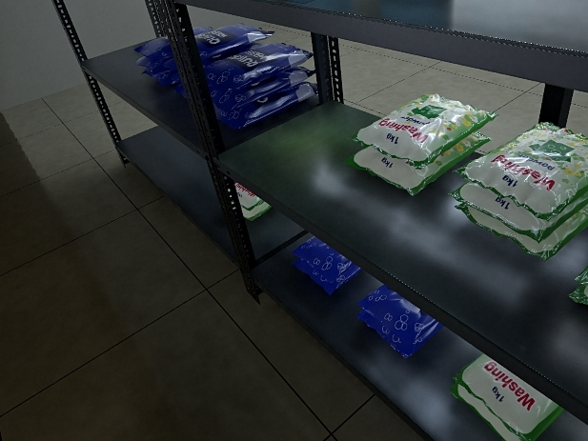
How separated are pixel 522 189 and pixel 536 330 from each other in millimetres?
193

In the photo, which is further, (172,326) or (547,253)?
(172,326)

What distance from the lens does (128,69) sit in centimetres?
168.2

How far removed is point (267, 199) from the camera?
3.030 ft

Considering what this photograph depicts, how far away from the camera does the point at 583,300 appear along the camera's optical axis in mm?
581

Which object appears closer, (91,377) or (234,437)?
(234,437)

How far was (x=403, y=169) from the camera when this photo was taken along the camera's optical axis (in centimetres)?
82.9

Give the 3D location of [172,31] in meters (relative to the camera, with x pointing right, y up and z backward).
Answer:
(-0.245, 0.383, -0.898)

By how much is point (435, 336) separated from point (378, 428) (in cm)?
23.7

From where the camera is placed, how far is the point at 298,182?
3.033 feet

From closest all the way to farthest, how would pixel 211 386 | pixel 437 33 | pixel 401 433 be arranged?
pixel 437 33, pixel 401 433, pixel 211 386

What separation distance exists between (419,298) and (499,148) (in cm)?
29.1

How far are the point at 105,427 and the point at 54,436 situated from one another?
0.396 ft

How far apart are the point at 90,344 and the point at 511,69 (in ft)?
4.37

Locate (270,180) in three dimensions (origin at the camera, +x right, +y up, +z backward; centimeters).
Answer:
(-4.8, 8.6, -94.6)

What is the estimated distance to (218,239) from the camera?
1436mm

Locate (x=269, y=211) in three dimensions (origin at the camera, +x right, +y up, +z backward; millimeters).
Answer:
(-80, 33, -1508)

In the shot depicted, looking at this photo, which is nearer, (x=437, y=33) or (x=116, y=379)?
(x=437, y=33)

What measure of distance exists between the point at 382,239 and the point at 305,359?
0.56 meters

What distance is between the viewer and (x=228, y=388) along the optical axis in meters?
1.17

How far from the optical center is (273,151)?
1.04 metres

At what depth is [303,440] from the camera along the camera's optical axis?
1.04 metres

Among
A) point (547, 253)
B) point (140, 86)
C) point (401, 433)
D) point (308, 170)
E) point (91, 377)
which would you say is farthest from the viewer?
point (140, 86)
